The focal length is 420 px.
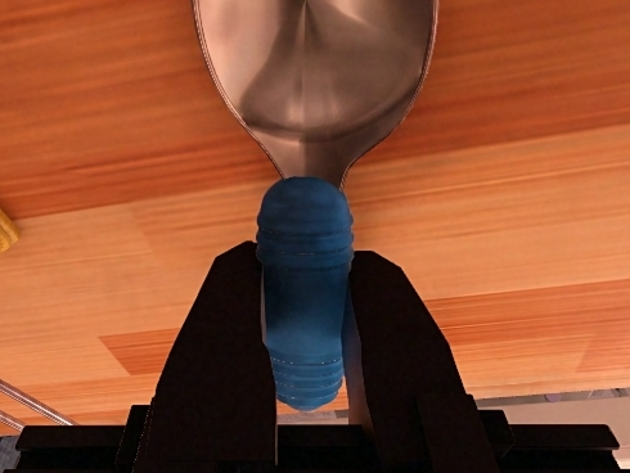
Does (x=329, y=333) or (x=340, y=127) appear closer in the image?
(x=340, y=127)

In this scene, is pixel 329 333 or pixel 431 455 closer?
pixel 431 455

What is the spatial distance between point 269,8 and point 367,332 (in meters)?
0.057

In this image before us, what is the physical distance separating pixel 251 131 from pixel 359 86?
19 millimetres

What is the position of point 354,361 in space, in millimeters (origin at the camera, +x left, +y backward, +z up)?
(-7, -84, -25)

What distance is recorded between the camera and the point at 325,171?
0.077m

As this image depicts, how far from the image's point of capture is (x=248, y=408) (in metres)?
0.066

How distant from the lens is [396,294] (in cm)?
8.7

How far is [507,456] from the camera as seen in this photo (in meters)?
0.074

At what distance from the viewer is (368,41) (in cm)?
6.4

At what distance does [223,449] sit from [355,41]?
0.064m

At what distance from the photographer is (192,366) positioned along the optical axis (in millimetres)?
70

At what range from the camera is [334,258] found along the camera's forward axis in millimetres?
87

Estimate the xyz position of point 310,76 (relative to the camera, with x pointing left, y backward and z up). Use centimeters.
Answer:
(0.1, -6.8, 2.6)

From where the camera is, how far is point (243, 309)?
80mm

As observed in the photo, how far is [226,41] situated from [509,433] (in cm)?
7.5

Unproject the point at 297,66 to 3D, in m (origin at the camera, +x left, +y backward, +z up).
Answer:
(0.003, -0.067, 0.028)

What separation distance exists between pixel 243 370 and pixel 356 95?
49 mm

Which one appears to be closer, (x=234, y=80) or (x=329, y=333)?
(x=234, y=80)

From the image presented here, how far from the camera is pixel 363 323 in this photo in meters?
0.080

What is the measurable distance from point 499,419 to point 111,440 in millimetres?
64
